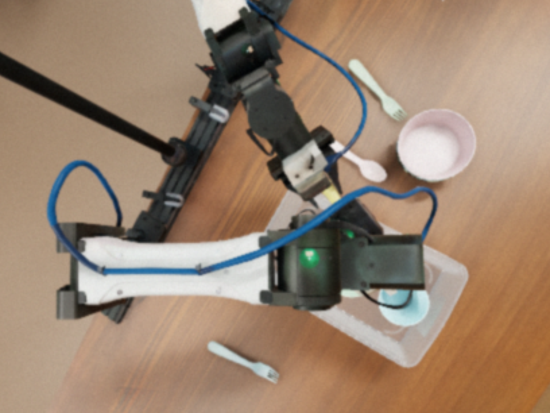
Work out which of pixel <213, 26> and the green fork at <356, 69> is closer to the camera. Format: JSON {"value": "pixel <213, 26>"}
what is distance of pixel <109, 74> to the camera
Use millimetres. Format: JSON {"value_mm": 1736}
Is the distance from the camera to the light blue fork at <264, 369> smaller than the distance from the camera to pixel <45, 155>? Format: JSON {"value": true}
